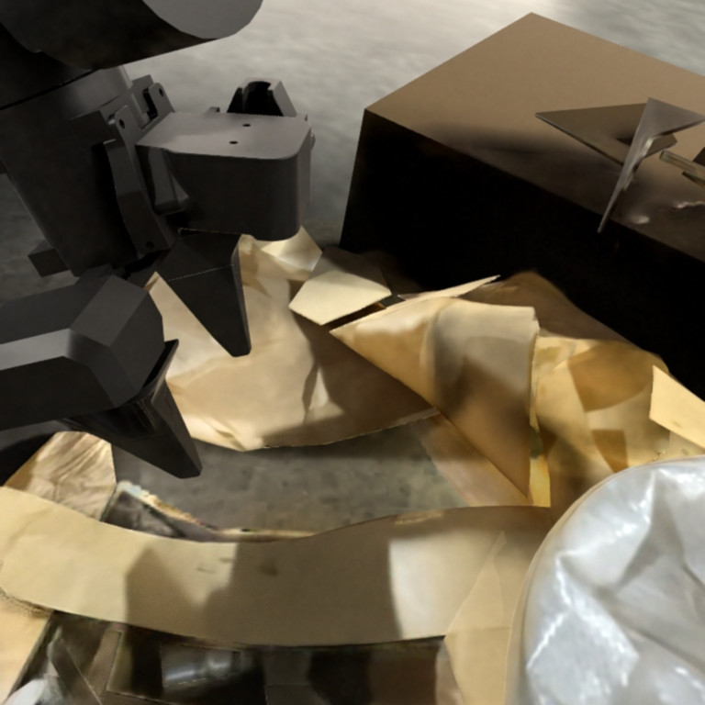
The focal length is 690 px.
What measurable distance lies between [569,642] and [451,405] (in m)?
0.221

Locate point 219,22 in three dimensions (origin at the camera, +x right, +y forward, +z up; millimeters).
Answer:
(-36, 186, 89)

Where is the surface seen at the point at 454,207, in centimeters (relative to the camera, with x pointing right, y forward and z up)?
(8.5, 57.6, 12.1)

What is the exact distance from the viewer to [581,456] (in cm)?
39.7

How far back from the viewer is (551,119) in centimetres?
53.2

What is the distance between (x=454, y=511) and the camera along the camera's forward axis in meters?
0.418

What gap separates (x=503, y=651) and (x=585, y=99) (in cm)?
51.8

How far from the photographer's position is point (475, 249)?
58.7 centimetres

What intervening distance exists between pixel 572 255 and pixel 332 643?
13.39 inches

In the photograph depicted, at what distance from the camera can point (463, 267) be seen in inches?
23.80

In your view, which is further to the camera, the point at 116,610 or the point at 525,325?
the point at 525,325

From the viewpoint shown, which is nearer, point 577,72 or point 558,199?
point 558,199

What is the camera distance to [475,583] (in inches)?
15.22

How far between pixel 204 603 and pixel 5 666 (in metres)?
0.108

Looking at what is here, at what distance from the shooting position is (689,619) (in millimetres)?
271

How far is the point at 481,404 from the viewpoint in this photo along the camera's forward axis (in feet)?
1.446

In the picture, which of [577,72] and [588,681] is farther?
[577,72]
